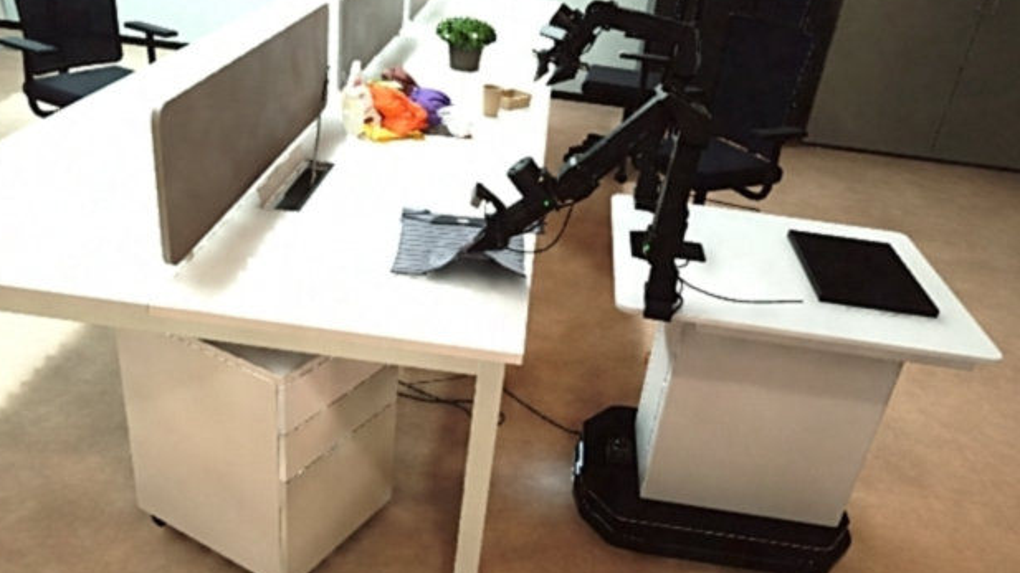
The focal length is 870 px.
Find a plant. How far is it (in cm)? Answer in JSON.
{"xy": [458, 43], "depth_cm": 334.6}
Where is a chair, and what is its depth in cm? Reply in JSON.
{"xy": [711, 180], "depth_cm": 345.3}
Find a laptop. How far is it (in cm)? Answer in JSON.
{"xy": [855, 274], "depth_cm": 200.9}
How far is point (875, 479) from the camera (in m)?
2.643
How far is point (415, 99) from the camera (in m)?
2.706
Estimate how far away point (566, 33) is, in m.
2.078
